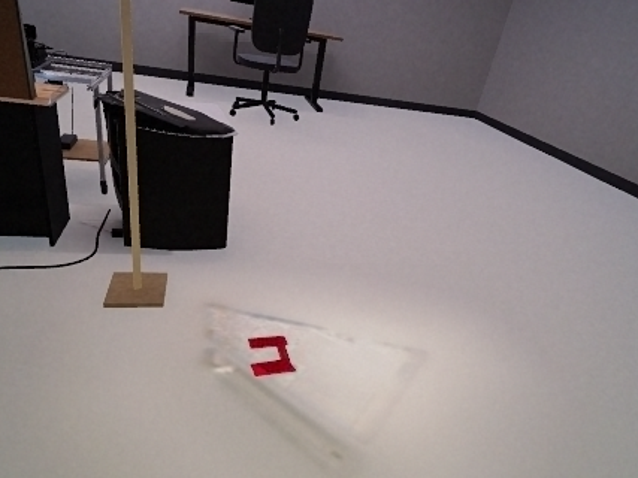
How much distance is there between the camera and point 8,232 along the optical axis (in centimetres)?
152.7

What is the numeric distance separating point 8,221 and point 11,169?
204 millimetres

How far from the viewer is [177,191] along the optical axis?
1.603 m

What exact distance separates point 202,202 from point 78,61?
1.010m

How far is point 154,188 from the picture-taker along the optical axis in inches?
62.41

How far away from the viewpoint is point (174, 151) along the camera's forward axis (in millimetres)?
1533

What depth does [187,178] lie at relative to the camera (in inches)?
62.65

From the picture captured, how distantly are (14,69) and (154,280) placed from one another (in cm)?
77.2

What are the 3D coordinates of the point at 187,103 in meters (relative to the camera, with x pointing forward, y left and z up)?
(1.840, 0.596, 0.583)

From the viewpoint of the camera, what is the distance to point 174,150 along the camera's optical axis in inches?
60.27

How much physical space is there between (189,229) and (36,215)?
523 mm

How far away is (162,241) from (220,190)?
30.9 centimetres

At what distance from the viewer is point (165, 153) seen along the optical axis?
1.530m

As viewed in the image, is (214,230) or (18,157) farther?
(214,230)

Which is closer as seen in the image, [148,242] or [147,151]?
[147,151]

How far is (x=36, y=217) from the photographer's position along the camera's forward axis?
1525 millimetres

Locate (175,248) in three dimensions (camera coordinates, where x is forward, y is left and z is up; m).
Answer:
(1.709, 0.601, -0.039)

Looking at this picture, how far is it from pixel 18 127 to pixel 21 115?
42 millimetres

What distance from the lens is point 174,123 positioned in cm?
143.7

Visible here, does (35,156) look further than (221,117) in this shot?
No

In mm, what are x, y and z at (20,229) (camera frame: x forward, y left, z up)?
(1532, 1101, 35)
